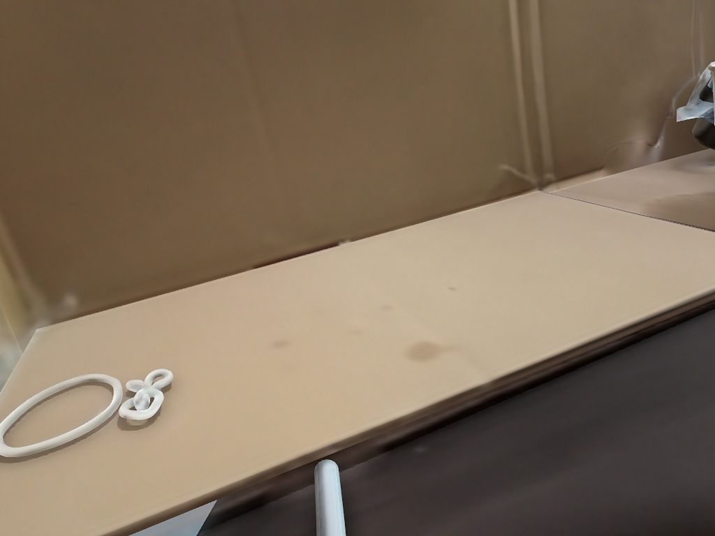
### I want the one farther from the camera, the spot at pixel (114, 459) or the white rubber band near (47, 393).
The white rubber band near (47, 393)

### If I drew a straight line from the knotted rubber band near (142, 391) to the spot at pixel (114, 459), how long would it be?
2.8 cm

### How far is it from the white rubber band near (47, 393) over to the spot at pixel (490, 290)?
20.1 cm

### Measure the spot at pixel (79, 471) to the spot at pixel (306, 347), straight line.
8.9 cm

